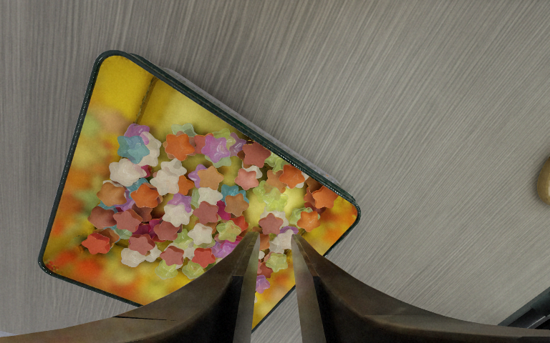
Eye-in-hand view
### Which way is the white jelly star at x=162, y=182 from the gripper, left or right?
left

### Which way is the orange jelly star at x=304, y=221 from the gripper, left or right?
right

### Which way is point x=59, y=153 from the gripper, left or right?
left

### Which way is the light orange jelly star at x=113, y=194 from the gripper, left or right?
left

### Which way is point x=364, y=128 from the gripper, left or right?
right

### Which way is point x=404, y=194 from the gripper, left or right?
right

### Would the hand remain short of the white jelly star at x=162, y=182 following a 10 millimetres forward move along its axis?
yes

